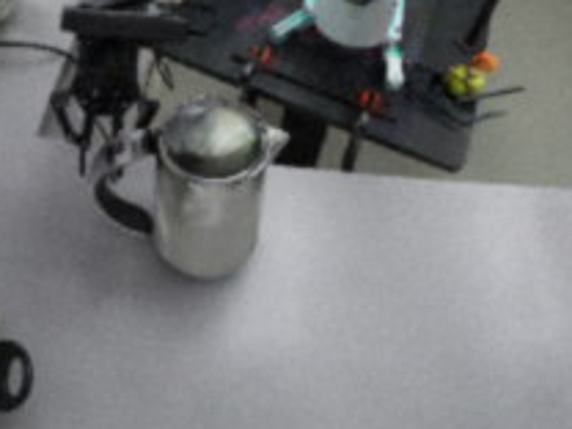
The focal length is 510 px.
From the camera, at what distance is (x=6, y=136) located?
73.8 cm

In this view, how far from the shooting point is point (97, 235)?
694 millimetres

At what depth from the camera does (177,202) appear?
0.54m

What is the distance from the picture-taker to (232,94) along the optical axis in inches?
79.47

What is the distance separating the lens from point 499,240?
2.580ft

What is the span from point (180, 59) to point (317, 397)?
58.7 centimetres

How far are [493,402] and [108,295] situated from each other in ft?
1.77

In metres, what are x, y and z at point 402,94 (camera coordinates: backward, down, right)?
(-0.855, -0.205, 0.202)

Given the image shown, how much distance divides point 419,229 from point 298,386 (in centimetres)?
30.6

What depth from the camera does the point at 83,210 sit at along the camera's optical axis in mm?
707

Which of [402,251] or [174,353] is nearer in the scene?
[174,353]

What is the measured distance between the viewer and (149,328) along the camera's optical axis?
2.124 feet

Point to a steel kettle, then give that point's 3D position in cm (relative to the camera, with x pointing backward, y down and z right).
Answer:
(207, 149), at (-51.2, -6.4, -7.9)

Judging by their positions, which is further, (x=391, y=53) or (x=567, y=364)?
(x=391, y=53)

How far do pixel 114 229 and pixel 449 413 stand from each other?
0.52 metres

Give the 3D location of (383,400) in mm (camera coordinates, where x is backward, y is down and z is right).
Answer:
(-645, 249, 122)

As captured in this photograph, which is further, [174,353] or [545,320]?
[545,320]

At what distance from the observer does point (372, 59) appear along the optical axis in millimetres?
887
